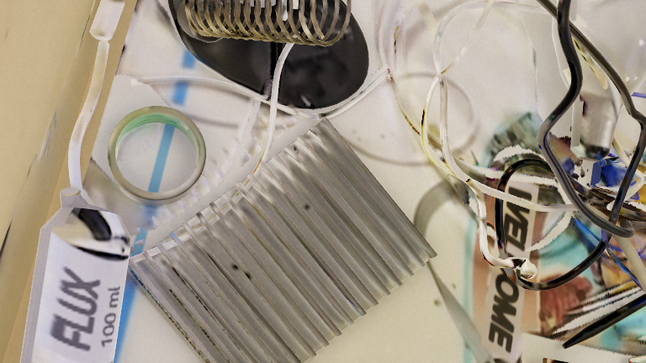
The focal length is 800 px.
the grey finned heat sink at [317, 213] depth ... 41 cm
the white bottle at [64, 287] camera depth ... 35 cm
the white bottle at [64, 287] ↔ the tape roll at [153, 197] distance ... 6 cm
